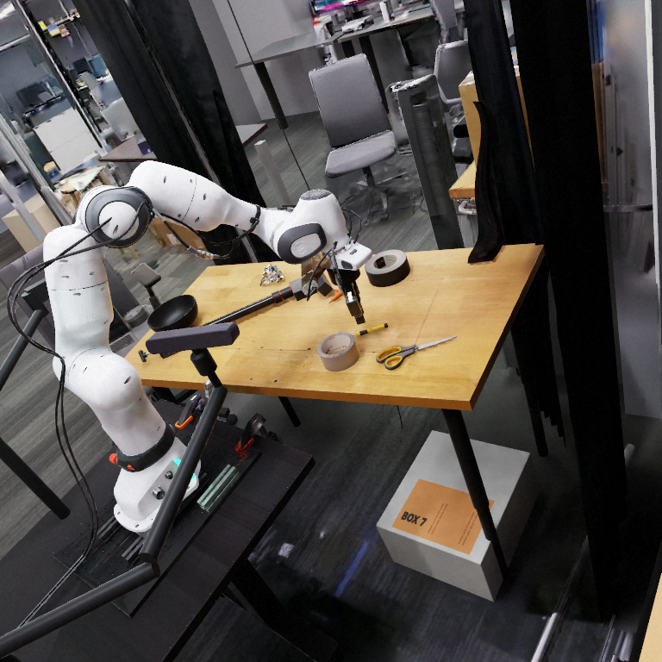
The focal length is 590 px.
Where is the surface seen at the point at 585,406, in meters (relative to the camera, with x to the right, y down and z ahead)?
(0.507, 0.150, 1.168)

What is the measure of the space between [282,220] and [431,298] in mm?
473

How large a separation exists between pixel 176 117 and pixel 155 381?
3.119 ft

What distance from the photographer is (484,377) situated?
1287 mm

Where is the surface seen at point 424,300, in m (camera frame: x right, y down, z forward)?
(0.249, -0.082, 1.564)

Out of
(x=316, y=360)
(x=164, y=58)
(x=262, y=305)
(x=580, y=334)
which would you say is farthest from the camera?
(x=164, y=58)

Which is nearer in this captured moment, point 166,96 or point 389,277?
point 389,277

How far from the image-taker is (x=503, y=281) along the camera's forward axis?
1511 millimetres

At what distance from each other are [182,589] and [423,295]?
91.9cm

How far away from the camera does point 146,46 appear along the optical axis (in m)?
1.859

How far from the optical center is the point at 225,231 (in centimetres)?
229.5

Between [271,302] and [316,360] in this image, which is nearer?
[316,360]

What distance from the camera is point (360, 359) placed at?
1.458 meters

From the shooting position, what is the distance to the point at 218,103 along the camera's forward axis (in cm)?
190.2

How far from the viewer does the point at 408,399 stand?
1305mm

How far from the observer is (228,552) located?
1.224 meters

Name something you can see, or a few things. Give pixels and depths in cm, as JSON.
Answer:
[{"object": "dark grey tape roll", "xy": [398, 269], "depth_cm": 165.4}, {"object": "scissors", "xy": [400, 354], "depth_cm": 140.4}]

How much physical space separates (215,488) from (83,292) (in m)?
0.525
